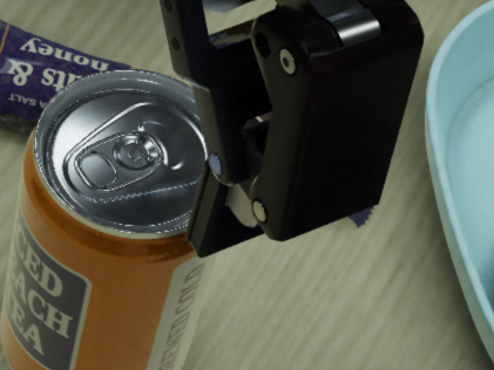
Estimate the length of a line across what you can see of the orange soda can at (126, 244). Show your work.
Actual size ~ 5.6 cm
Opposite edges: (13, 228), (216, 257)
Size in pixels = sqrt((216 - 13)**2 + (257 - 228)**2) = 205 px
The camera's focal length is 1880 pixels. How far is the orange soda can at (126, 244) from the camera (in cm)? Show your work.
Distance from the camera = focal length * actual size / size in pixels = 1880 * 5.6 / 205 = 51.4 cm
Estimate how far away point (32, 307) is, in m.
0.524
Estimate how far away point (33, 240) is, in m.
0.501
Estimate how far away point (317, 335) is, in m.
0.595
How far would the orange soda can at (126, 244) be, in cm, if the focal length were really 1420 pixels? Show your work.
Distance from the camera = focal length * actual size / size in pixels = 1420 * 5.6 / 205 = 38.8 cm
